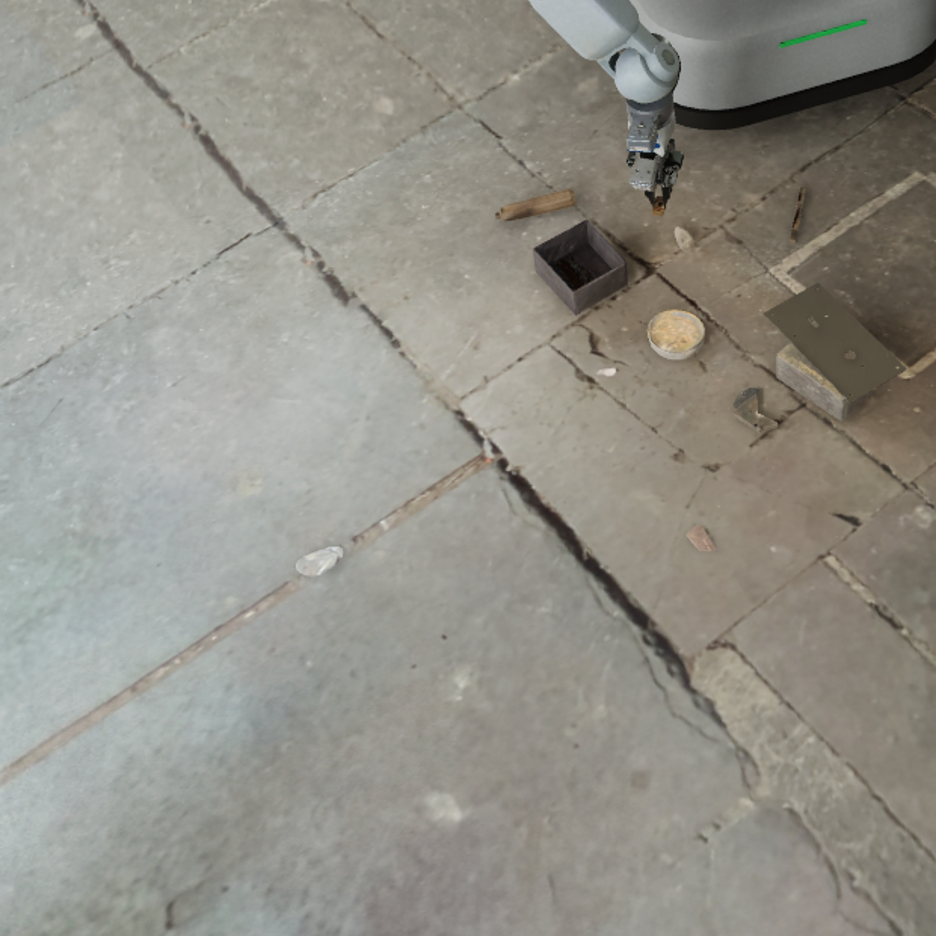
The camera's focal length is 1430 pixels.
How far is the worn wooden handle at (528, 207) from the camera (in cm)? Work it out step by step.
Physical size ≈ 14.9 cm
Opposite edges: (495, 216), (575, 196)
Apparent size = √((575 - 495)² + (216 - 196)²) = 82 px
Depth = focal length · physical size / apparent size = 1430 · 14.9 / 82 = 259.8 cm
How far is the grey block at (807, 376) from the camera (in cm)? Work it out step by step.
Physical size ≈ 14.6 cm
Opposite edges: (776, 359), (857, 405)
Apparent size = √((857 - 776)² + (405 - 359)²) = 93 px
Depth = focal length · physical size / apparent size = 1430 · 14.6 / 93 = 224.5 cm
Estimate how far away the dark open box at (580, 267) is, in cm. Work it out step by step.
Physical size ≈ 14.3 cm
Opposite edges: (561, 233), (600, 301)
Apparent size = √((600 - 561)² + (301 - 233)²) = 78 px
Depth = focal length · physical size / apparent size = 1430 · 14.3 / 78 = 262.2 cm
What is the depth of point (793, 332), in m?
2.277
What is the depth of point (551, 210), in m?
2.587
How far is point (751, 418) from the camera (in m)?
2.252
